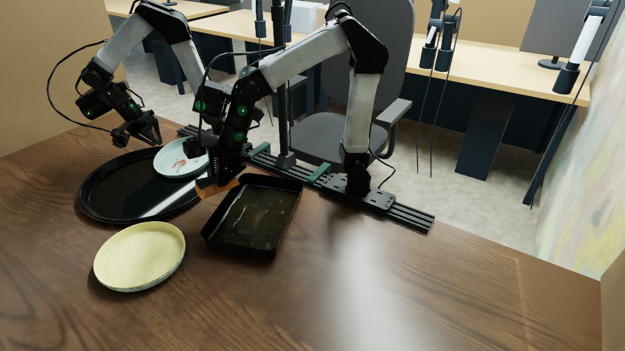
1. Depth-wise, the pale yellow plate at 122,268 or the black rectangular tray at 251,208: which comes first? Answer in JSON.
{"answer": "pale yellow plate"}
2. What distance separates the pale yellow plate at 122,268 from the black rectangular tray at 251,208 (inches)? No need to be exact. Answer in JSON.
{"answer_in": 13}
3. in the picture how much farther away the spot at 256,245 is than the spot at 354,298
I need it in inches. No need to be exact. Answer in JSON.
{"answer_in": 4}
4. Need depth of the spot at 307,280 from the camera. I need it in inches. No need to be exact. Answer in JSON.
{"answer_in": 29}
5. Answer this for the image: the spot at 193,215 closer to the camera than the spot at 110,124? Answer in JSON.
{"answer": true}
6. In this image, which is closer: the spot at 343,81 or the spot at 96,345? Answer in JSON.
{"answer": "spot at 96,345"}
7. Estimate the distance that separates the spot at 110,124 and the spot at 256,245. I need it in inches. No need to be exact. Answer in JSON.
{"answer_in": 35}
